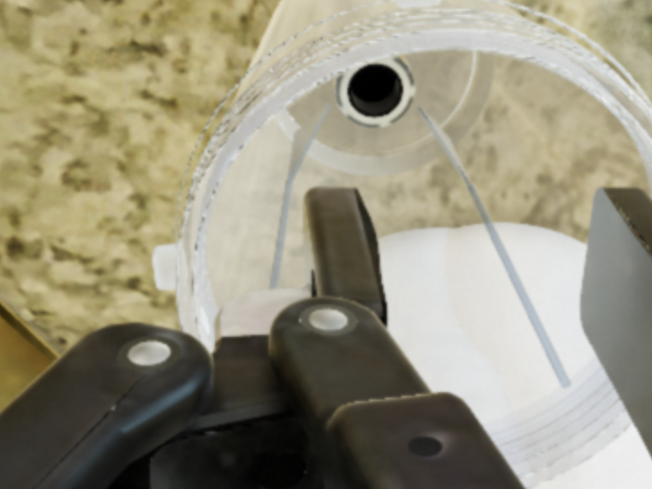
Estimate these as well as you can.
The spot at (328, 371): less than 0.19 metres from camera? Yes or no?

Yes

Could you work out the distance between the spot at (384, 126) and the spot at (196, 475)? Use metres. Use a full sentence.

The direct distance between the spot at (384, 126) and the spot at (196, 475) works out to 0.252 metres.

How do the spot at (627, 393) and the spot at (126, 262) compare, which is closer to the camera? Use a full sentence.

Between the spot at (627, 393) and the spot at (126, 262), the lens is nearest to the spot at (627, 393).

What's nearer the camera in this picture, the spot at (332, 396) or the spot at (45, 17)? Use a full sentence.

Of the spot at (45, 17) and the spot at (332, 396), the one nearer the lens is the spot at (332, 396).

